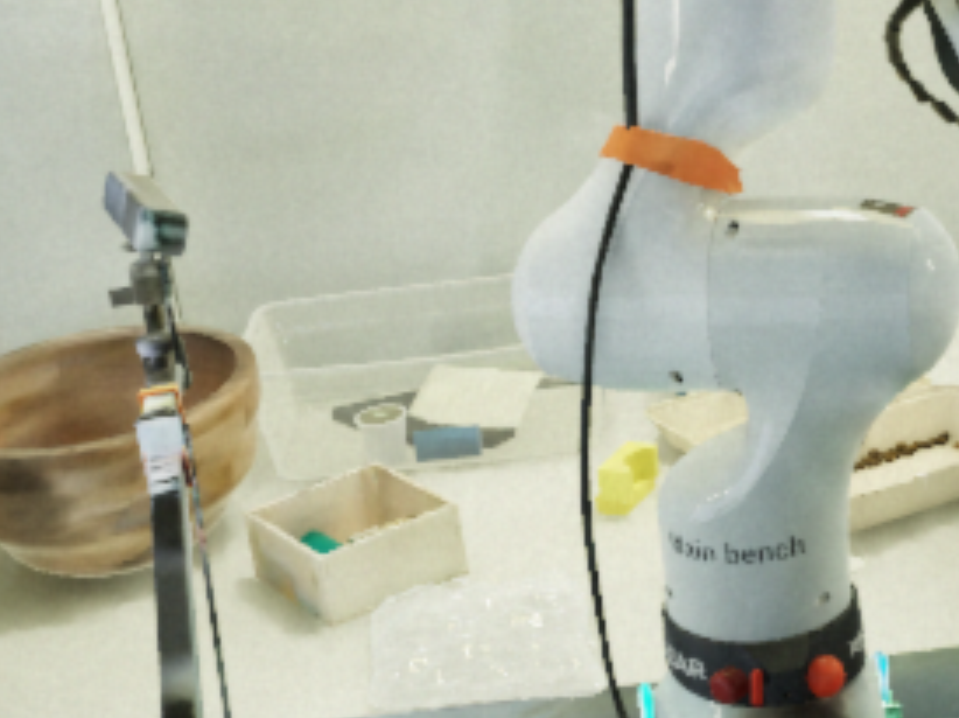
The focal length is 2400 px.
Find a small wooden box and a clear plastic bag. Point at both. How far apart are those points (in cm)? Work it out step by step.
Small wooden box: at (334, 586), depth ≈ 192.4 cm
Clear plastic bag: at (456, 635), depth ≈ 179.4 cm
Difference in the image plane ≈ 10.1 cm
Depth difference = 192.4 - 179.4 = 13.0 cm
Straight-line distance = √(difference in the image plane² + depth difference²) = √(10.1² + 13.0²) = 16.5 cm
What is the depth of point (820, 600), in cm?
140.1
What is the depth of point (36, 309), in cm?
236.2
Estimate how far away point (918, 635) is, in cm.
177.8
